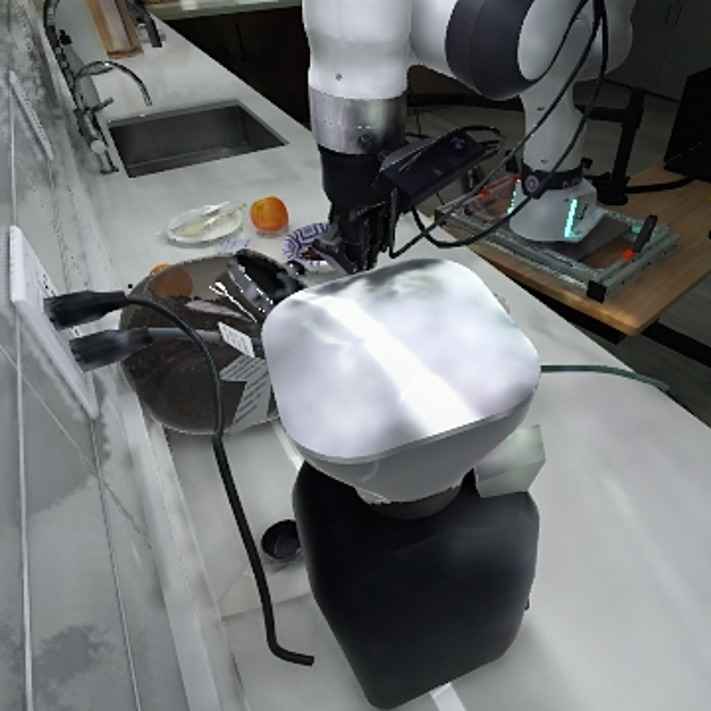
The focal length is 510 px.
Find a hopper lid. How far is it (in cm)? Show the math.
Pixel: (340, 370)
Edge pixels: (274, 393), (517, 323)
Apparent size = √((517 - 274)² + (393 - 323)²) = 253 px
True size ≈ 11.9 cm
Depth = focal length · true size / apparent size = 510 · 11.9 / 253 = 24.0 cm
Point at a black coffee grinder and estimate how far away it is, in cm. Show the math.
Pixel: (431, 518)
Edge pixels: (310, 583), (538, 537)
Apparent size = √((538 - 310)² + (583 - 537)²) = 233 px
True size ≈ 14.1 cm
Depth = focal length · true size / apparent size = 510 · 14.1 / 233 = 30.9 cm
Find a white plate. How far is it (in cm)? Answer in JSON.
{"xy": [232, 224], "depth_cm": 105.6}
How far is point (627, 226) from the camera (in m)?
1.130
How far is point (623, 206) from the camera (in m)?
1.288
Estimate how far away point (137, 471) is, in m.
0.478
